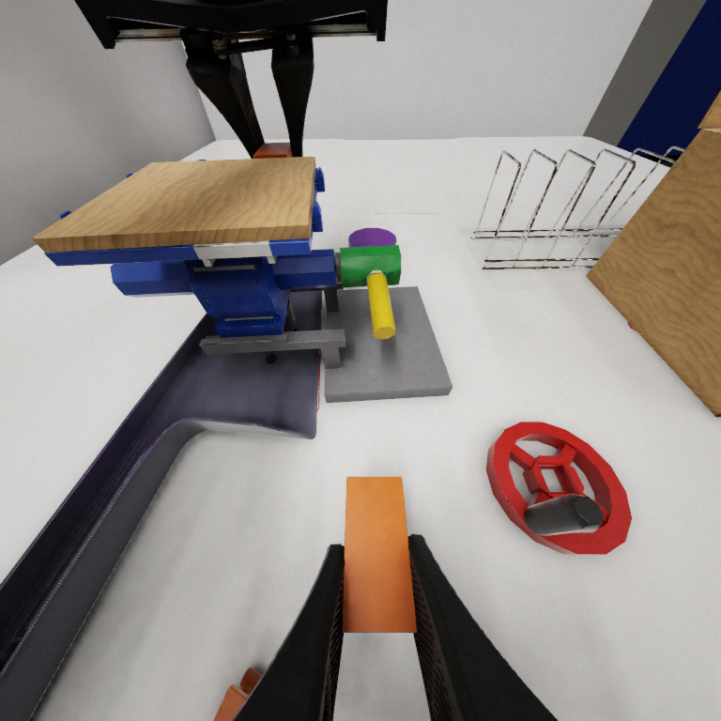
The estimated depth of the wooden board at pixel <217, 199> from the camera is 122 mm.
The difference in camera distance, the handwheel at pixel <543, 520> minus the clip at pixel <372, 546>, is 29 mm.
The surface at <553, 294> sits 279 mm from the camera.
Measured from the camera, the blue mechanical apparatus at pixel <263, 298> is 154 mm away.
